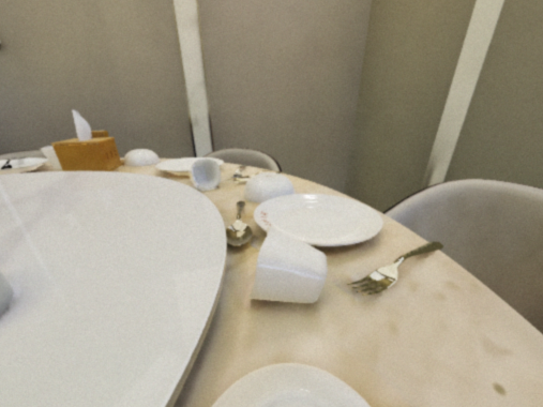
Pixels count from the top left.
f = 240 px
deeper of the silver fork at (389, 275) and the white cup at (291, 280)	silver fork
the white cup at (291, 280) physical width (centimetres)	7
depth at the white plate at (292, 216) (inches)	16
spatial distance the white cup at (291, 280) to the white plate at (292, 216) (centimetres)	22
